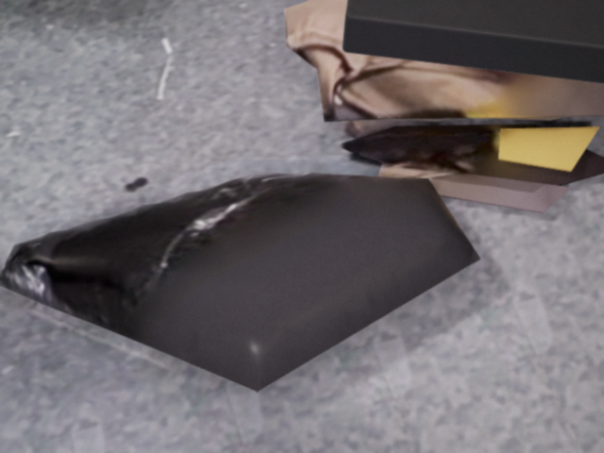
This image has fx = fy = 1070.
Hey, which is nearer the camera, the spot at (130, 135) or the black plastic bag near (257, 249)? Reply in plain English.

That's the black plastic bag near (257, 249).

Is the spot at (192, 131) farther from the camera than the spot at (109, 268), or is it the other way around? Reply in plain English.

The spot at (192, 131), it's more distant.

Is it the spot at (125, 363) or the spot at (33, 46) that's farther from the camera? Reply in plain English.

The spot at (33, 46) is more distant.

Tell me which of the spot at (435, 119) and the spot at (253, 317) sits nearer to the lens. Reply in plain English.

The spot at (253, 317) is nearer.

Distance from the spot at (125, 363) to the black plastic bag near (257, 249)? Reply in plain English.

0.125 metres or so.

